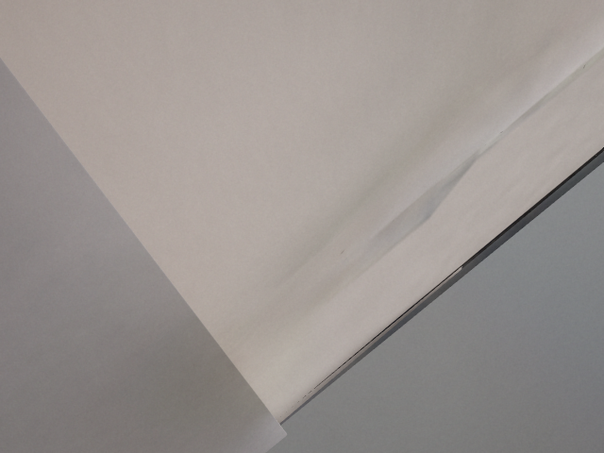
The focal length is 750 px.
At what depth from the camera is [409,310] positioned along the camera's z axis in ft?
10.518

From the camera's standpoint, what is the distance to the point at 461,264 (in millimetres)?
3269

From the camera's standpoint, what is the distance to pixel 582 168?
348.2 centimetres

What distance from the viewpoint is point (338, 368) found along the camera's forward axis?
3133 mm

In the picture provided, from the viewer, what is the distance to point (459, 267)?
3.263 metres

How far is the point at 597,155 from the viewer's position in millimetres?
3491

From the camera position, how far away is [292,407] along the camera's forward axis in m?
3.086

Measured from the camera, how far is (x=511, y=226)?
3.394m

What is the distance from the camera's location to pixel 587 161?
340.7 cm
